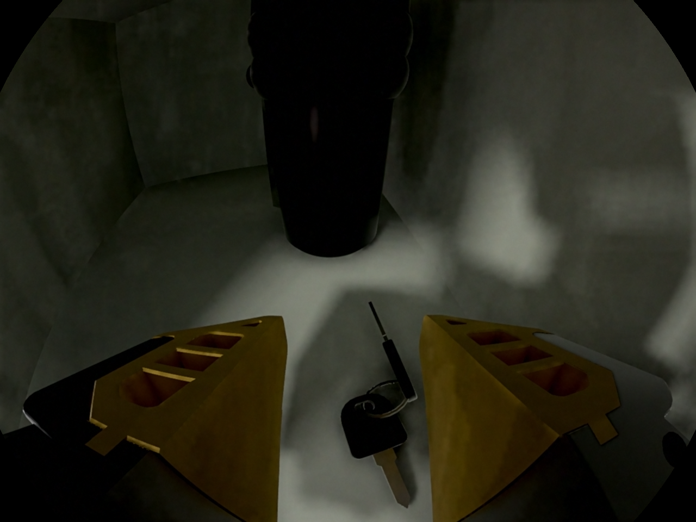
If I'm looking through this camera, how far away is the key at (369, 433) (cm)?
8.5cm.
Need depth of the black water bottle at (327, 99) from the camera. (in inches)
4.0in.
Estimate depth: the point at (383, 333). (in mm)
110mm.
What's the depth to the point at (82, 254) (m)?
0.154m.
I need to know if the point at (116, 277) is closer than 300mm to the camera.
Yep.
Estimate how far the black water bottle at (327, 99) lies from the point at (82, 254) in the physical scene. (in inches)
9.5in.
